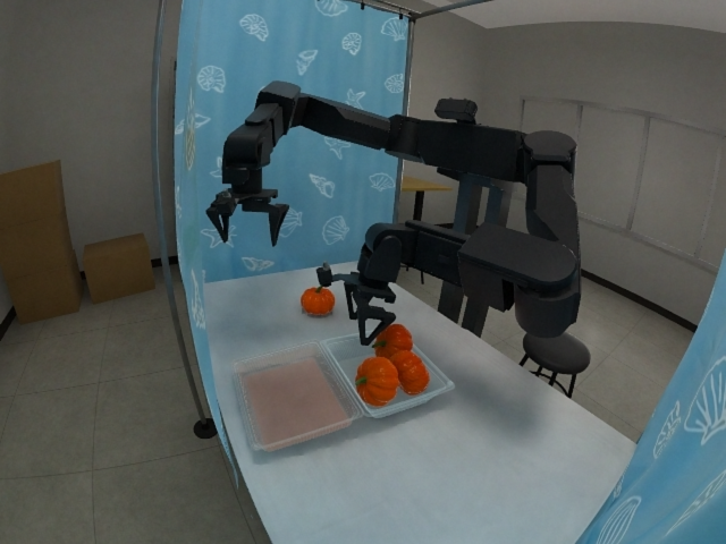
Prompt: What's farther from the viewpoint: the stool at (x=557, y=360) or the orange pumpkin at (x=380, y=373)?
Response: Probably the stool.

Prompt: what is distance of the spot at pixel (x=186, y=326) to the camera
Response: Roughly 199.5 cm from the viewpoint.

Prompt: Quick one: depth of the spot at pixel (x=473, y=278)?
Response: Looks like 47.6 cm.

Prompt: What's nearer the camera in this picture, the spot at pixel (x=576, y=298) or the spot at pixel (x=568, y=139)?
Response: The spot at pixel (x=576, y=298) sits closer.

